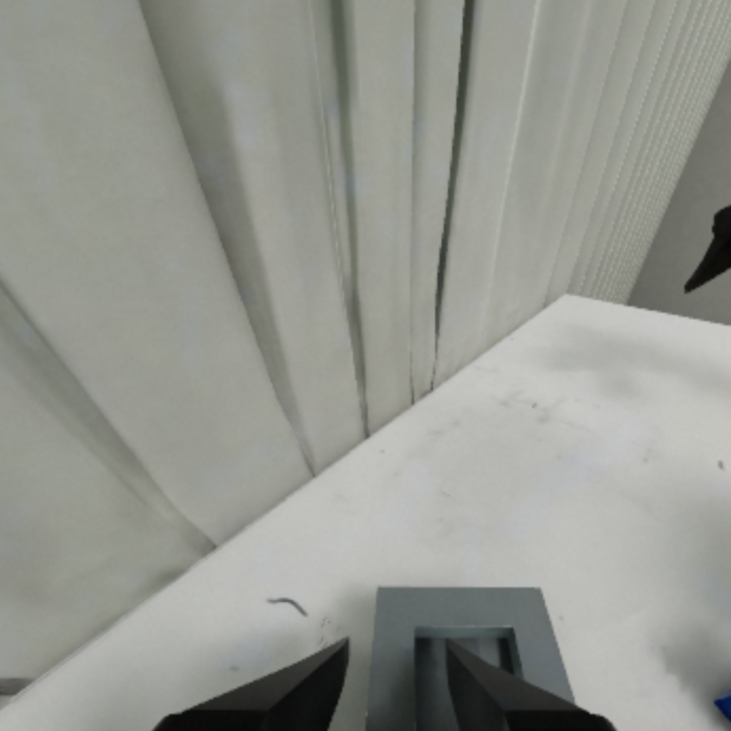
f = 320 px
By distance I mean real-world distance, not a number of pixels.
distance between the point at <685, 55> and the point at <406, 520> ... 59.6 inches
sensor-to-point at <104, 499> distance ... 8.6 inches
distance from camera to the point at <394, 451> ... 14.5 inches
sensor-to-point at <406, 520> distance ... 10.9 inches
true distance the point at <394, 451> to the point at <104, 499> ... 9.8 inches
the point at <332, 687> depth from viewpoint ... 4.1 inches
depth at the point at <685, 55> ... 39.8 inches
